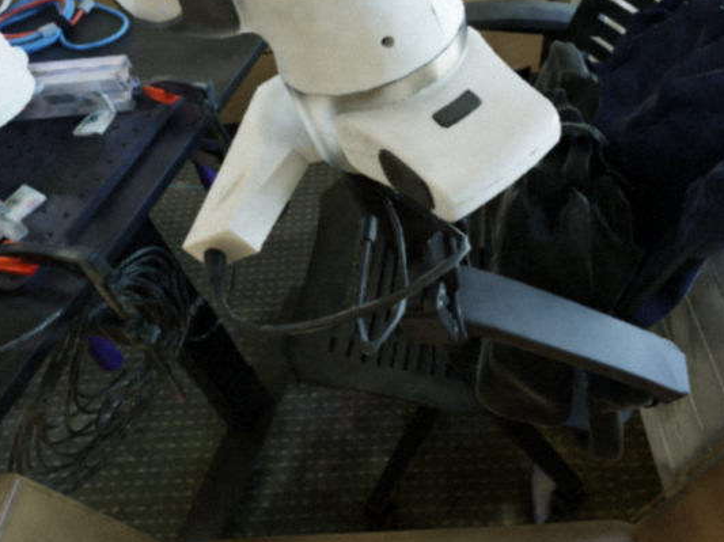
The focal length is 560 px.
### Tell which is farther away: the grey cable at [49, 321] or the point at [531, 332]. Use a full sentence.
Between the grey cable at [49, 321] and the point at [531, 332], the one lying at greater depth is the grey cable at [49, 321].

### Tell which is farther away: the point at [503, 523] or the point at [550, 409]. Use a full sentence.
Between the point at [503, 523] and the point at [550, 409], the one lying at greater depth is the point at [503, 523].

### Tell which is farther away: the point at [674, 75] or the point at [397, 476]. Use a full sentence.
Between the point at [674, 75] and the point at [397, 476], the one lying at greater depth is the point at [397, 476].

### Tell which is farther away: the point at [117, 250] or the point at [220, 174]. Use a full sentence.
Between the point at [117, 250] and the point at [220, 174], the one lying at greater depth is the point at [117, 250].

### How much is the distance from the point at [503, 523] to the point at [550, 409]? Use a full sentence.
The estimated distance from the point at [550, 409] to the point at [503, 523] is 50.1 cm.

### Estimate the real-world distance between the grey cable at [49, 321] and the point at [397, 476]. Use a full sentence.
The real-world distance between the grey cable at [49, 321] and the point at [397, 476] is approximately 64.5 cm.

### If you measured straight from the point at [674, 75] to the point at [531, 332] with a ruler, what would you get? Use a full sentence.
A string stretched from the point at [674, 75] to the point at [531, 332] would measure 22.2 cm.

